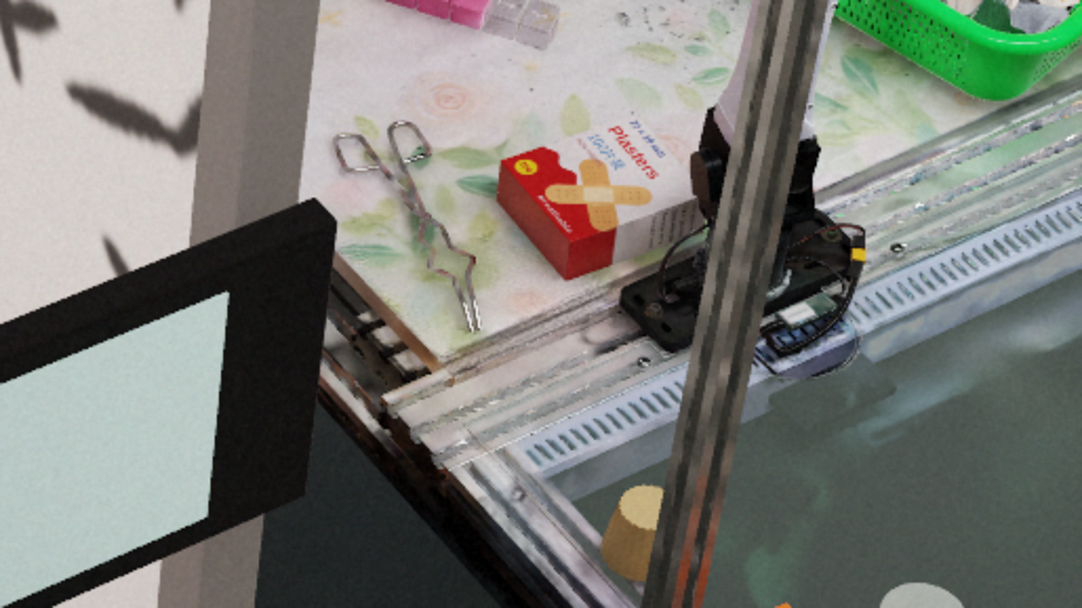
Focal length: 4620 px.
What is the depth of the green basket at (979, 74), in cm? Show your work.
Physical size ≈ 19.0 cm
Opposite edges: (840, 17), (1067, 56)
Size in the image = √((1067 − 840)² + (56 − 17)²) = 230 px
Depth = focal length × physical size ÷ size in the image = 4620 × 19.0 ÷ 230 = 381.7 cm
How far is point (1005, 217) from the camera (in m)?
3.691
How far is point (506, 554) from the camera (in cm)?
340.7
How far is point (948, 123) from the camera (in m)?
3.773
